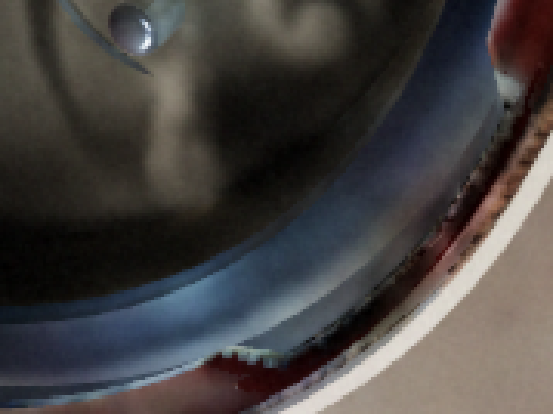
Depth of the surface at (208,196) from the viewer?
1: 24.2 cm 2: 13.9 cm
1
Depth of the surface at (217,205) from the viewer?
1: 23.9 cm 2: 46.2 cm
1
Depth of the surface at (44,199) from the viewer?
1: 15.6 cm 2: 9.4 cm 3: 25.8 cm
3
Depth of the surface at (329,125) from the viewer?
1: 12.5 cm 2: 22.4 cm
2
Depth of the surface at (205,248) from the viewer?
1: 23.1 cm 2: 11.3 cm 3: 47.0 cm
1
